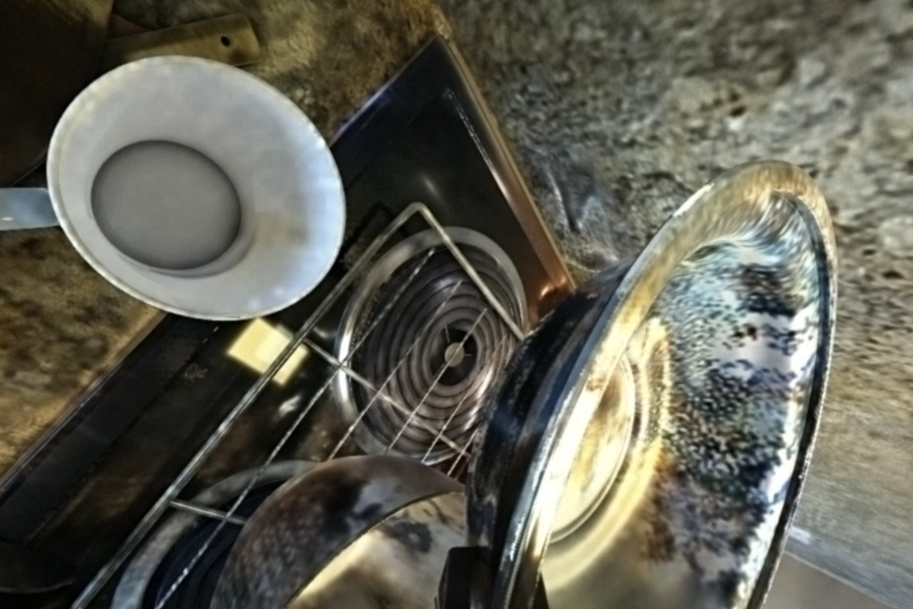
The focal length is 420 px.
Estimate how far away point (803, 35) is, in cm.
21.9
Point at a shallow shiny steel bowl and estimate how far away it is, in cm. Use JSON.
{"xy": [626, 420], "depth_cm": 24.0}
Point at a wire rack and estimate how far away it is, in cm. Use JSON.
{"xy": [101, 577], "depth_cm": 23.7}
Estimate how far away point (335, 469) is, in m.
0.259
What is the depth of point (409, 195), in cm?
33.9
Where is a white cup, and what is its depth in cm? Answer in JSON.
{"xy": [158, 161], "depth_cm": 20.9}
